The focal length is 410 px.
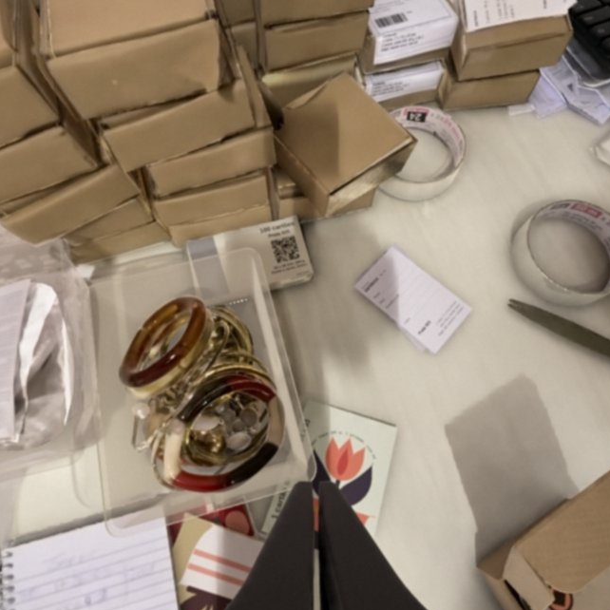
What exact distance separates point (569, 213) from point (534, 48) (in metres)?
0.131

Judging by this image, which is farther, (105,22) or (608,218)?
(608,218)

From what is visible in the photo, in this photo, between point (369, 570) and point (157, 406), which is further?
point (157, 406)

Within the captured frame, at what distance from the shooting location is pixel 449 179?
13.17 inches

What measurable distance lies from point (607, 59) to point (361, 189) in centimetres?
25.6

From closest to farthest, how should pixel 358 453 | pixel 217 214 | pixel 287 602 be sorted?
1. pixel 287 602
2. pixel 358 453
3. pixel 217 214

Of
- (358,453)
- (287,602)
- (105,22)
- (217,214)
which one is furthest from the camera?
(217,214)

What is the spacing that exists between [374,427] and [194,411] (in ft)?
0.411

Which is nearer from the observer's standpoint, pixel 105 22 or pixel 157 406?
pixel 105 22

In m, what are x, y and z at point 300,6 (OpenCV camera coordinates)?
(-0.003, -0.197, 0.269)

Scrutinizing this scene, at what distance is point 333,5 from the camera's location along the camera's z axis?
0.275 m

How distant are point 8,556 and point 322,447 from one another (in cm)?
20.8

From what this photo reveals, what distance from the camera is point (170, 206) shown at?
0.277 meters

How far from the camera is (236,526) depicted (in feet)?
0.870

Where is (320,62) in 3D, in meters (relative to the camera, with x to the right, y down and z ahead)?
(0.012, -0.189, 0.317)

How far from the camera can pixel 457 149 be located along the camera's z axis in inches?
13.85

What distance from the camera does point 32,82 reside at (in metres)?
0.178

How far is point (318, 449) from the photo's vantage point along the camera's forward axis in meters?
0.280

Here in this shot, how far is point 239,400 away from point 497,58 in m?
0.330

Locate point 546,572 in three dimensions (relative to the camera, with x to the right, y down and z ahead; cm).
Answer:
(10.3, 11.4, 17.3)

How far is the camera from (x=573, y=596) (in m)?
0.231

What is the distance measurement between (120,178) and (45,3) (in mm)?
86

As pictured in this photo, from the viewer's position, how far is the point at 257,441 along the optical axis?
0.276 m
